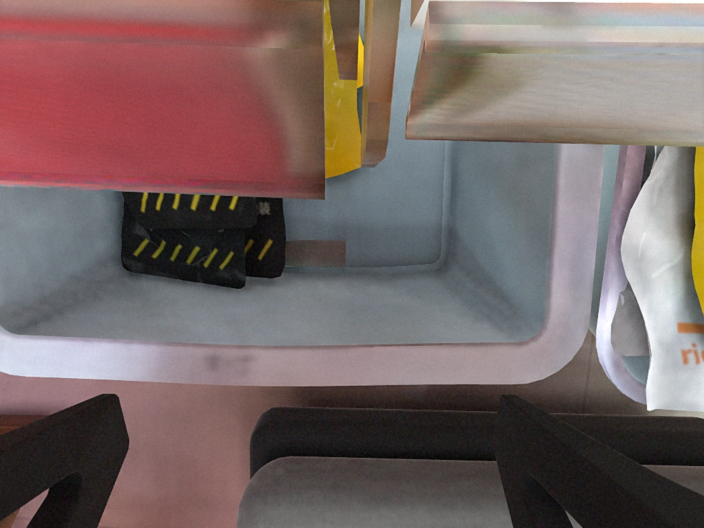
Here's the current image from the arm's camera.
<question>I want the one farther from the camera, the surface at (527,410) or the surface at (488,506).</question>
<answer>the surface at (488,506)</answer>
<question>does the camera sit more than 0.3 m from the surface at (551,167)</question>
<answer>no</answer>
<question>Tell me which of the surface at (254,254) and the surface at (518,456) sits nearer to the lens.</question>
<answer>the surface at (518,456)</answer>
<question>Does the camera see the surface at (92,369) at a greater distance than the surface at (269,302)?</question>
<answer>no</answer>
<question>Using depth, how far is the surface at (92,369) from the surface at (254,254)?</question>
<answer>0.11 m</answer>
